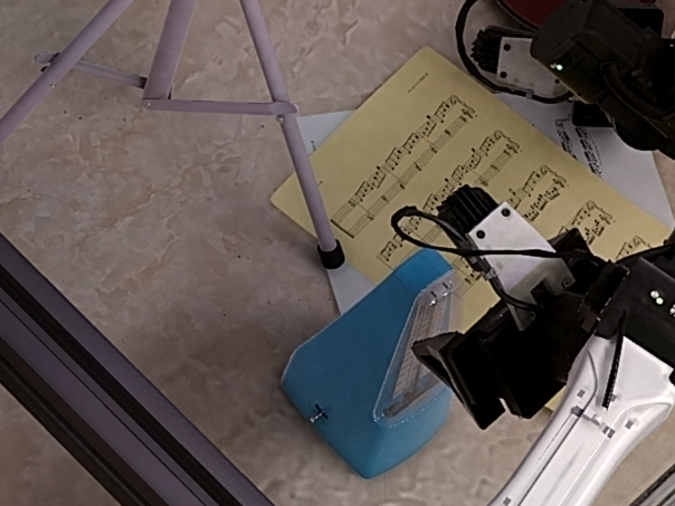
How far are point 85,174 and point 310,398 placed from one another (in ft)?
0.839

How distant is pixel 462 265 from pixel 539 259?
415 millimetres

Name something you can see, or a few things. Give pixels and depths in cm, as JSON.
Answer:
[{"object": "pale lilac music stand", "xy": [159, 78], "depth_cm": 215.1}]

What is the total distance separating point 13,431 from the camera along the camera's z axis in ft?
6.844

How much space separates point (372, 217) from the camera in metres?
2.244

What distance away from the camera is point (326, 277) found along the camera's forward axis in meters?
2.211

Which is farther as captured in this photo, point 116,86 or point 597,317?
point 116,86

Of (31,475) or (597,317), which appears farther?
(31,475)

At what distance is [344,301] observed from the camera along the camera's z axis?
2.198 meters

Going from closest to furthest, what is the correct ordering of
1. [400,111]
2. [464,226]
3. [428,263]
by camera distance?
[464,226] < [428,263] < [400,111]

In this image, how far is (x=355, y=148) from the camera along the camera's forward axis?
227.3 cm

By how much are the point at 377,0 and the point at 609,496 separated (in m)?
0.469

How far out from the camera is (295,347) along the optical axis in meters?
2.173

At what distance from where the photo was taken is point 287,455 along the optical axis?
2.125 metres

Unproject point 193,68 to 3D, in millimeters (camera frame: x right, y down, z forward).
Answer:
(-114, -147, 2281)

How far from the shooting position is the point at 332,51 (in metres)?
2.320

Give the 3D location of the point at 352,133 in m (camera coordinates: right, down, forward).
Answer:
(0.012, -0.095, 2.279)

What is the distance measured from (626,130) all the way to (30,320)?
1.207 m
